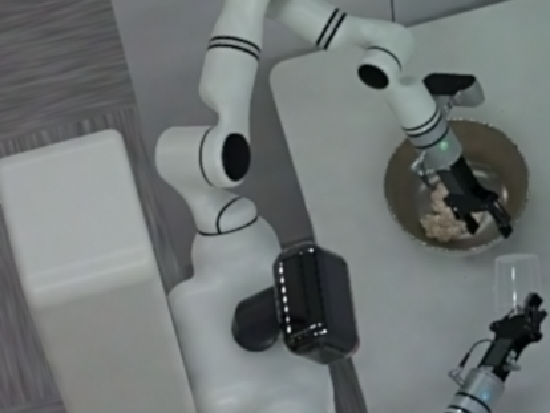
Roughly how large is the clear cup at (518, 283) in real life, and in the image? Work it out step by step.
Actual span: about 8.6 cm
Opposite edges: (518, 253), (518, 313)
Span in pixels = 313 - 253 = 60 px
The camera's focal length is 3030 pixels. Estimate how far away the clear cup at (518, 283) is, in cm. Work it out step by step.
Depth = focal length * actual span / span in pixels = 3030 * 8.6 / 60 = 434.3 cm
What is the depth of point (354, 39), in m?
4.113
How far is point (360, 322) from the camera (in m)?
4.496
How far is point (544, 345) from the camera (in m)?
4.478
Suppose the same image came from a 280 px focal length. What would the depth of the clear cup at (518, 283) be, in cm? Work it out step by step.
Depth = focal length * actual span / span in pixels = 280 * 8.6 / 60 = 40.1 cm
